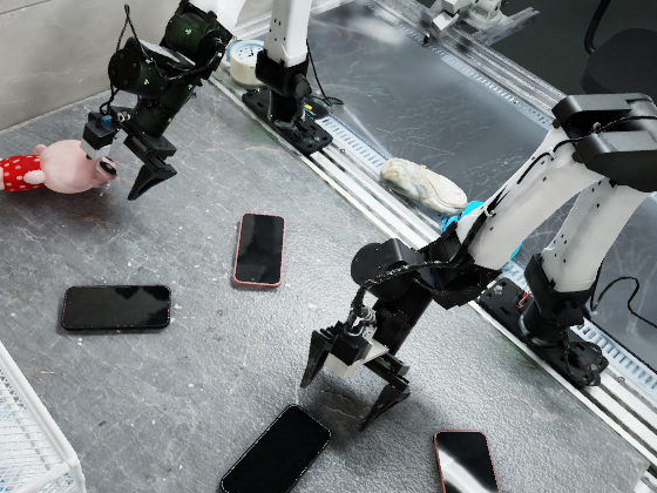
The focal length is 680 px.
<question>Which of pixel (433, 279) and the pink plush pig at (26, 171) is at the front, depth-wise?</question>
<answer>pixel (433, 279)</answer>
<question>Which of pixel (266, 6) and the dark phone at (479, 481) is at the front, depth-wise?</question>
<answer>dark phone at (479, 481)</answer>
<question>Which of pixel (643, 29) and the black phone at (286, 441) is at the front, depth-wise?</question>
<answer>black phone at (286, 441)</answer>
